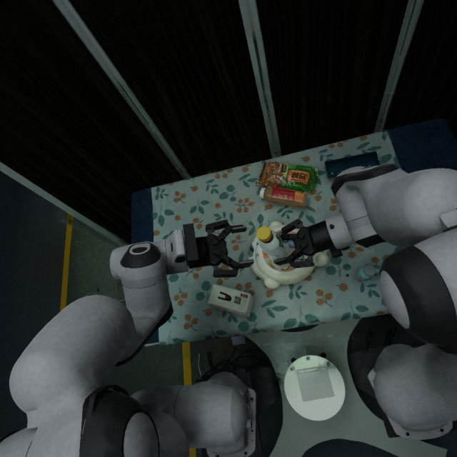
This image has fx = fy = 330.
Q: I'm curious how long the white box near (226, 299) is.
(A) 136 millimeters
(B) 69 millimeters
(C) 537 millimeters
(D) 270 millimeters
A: A
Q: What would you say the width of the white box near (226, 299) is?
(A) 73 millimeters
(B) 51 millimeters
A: A
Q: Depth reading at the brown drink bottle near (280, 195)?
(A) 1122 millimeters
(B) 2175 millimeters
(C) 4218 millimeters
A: A
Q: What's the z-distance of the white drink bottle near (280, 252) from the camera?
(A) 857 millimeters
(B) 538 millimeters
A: A
